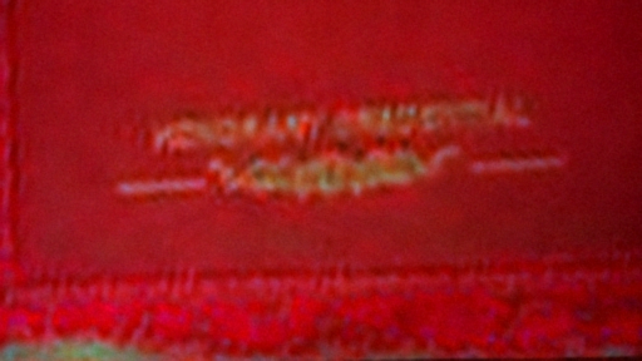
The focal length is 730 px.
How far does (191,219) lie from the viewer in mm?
137

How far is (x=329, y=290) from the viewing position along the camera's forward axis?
0.137 metres

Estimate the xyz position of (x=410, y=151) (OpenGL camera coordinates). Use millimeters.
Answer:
(16, 5, -134)

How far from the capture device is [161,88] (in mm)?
135

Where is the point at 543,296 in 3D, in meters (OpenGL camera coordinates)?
(0.041, -0.021, -0.135)

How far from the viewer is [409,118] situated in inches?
5.26

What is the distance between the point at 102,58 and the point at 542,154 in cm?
8.2

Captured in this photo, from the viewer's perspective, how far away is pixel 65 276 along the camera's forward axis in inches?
5.46

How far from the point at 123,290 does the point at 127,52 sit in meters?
0.045

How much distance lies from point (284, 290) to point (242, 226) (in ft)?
0.047

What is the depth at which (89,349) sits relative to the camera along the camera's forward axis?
14.0 cm

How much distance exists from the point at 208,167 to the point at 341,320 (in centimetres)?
3.8

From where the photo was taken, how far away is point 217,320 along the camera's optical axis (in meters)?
0.138

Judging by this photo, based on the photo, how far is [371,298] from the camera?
13.7 centimetres

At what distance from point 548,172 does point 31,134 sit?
0.096 meters

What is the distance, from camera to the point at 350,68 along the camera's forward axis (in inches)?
5.24

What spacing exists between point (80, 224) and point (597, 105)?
0.320 feet

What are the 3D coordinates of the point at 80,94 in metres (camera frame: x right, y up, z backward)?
(-0.044, 0.016, -0.136)
